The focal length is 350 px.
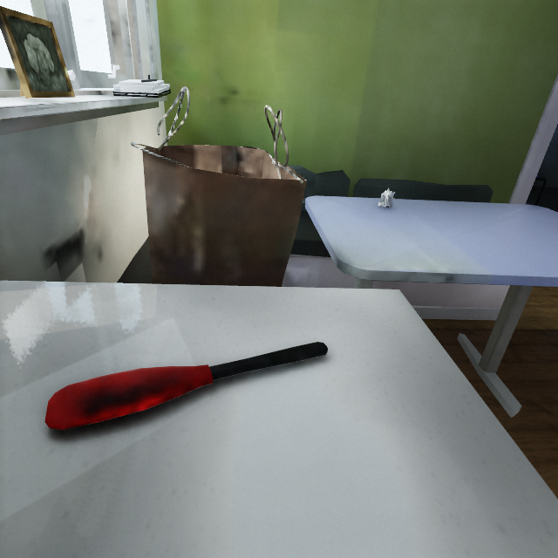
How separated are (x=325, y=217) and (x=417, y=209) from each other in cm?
44.1

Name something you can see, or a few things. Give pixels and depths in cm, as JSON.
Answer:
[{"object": "red spatula", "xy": [82, 403], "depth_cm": 24.8}, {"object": "paper bag", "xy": [241, 234], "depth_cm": 51.7}]

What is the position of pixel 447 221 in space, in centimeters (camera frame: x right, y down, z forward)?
(63.6, -21.5, 133.2)

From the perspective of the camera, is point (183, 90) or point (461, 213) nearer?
point (183, 90)

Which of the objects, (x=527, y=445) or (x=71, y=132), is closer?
(x=71, y=132)

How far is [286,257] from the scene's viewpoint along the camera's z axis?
1.848 ft

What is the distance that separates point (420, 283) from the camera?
1.994 m

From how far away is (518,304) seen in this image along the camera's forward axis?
1.484m

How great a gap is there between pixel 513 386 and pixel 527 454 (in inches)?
15.34

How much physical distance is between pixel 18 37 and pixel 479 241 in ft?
4.255

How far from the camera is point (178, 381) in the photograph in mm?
269

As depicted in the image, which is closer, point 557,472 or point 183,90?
point 183,90

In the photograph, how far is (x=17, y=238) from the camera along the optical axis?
720 millimetres

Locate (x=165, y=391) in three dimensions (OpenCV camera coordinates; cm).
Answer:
(-8.4, 8.3, 26.0)

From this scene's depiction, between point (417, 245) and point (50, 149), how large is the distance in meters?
1.021

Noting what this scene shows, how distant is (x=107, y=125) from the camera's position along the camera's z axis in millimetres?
1177

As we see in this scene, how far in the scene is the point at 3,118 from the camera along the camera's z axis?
579mm

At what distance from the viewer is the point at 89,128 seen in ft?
3.408
